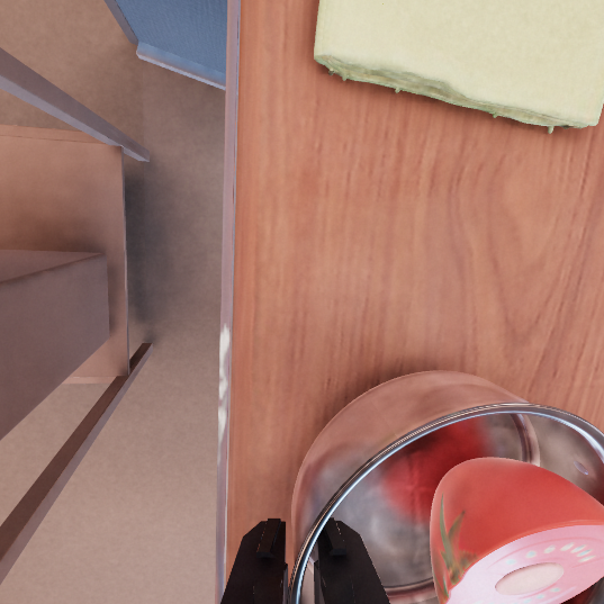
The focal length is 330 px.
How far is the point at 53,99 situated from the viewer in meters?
0.34

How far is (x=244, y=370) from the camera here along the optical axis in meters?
0.13

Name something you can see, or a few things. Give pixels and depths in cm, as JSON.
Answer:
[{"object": "tomato", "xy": [489, 561], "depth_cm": 8.8}]

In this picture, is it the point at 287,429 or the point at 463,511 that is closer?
the point at 463,511

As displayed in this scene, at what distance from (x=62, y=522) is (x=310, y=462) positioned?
117.6 centimetres

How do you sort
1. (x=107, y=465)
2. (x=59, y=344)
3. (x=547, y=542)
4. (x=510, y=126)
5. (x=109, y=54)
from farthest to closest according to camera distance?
(x=107, y=465), (x=109, y=54), (x=59, y=344), (x=510, y=126), (x=547, y=542)

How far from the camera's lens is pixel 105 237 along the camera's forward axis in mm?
589

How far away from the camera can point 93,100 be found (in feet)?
2.19

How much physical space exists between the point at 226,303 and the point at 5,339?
0.38m

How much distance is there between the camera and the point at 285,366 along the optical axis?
128mm

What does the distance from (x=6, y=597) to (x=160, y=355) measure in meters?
0.81

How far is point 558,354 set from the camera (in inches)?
5.91

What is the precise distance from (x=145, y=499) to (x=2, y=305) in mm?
820

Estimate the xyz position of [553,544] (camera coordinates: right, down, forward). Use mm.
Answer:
(60, 57, 88)

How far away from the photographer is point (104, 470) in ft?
2.96

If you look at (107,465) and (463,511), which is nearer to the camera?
(463,511)

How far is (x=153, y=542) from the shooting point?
98.7cm

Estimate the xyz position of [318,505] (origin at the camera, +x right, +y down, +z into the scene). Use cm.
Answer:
(0.4, 5.0, 8.7)
